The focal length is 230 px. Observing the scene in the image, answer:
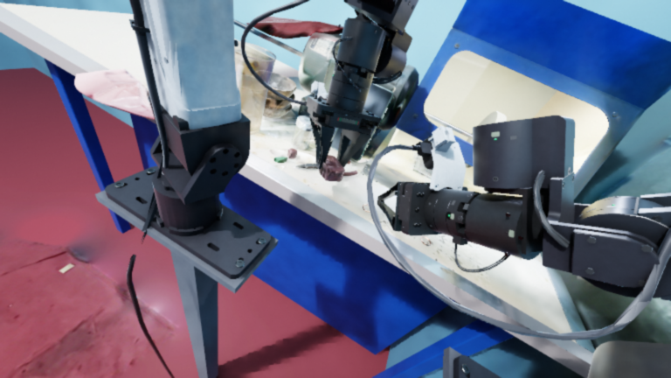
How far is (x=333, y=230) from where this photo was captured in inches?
31.48

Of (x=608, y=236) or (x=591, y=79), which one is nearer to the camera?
(x=608, y=236)

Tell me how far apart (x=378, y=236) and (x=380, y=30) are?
0.989 ft

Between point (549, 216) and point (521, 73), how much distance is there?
33.4 centimetres

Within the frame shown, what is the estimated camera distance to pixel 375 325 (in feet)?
3.223

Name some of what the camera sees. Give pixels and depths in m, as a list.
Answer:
- small round lidded container [298,139]: 0.507 m
- dark red cloth [304,29]: 0.567 m
- pink plastic bag [115,87]: 0.427 m

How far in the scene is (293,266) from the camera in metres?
1.009

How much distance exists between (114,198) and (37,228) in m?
1.336

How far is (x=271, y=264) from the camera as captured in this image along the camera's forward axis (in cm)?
107.8

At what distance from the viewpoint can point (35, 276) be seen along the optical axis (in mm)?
926

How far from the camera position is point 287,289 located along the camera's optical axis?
113.3 centimetres

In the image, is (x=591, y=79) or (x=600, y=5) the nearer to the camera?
(x=591, y=79)

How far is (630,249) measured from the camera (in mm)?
143

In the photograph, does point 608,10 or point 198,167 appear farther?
point 608,10

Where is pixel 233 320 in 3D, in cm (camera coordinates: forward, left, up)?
(102.9, 44.9, -58.0)

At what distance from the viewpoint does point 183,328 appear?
954 mm

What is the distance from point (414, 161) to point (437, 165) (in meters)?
0.395

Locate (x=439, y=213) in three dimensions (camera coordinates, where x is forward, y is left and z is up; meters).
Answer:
(0.272, -0.122, -0.028)
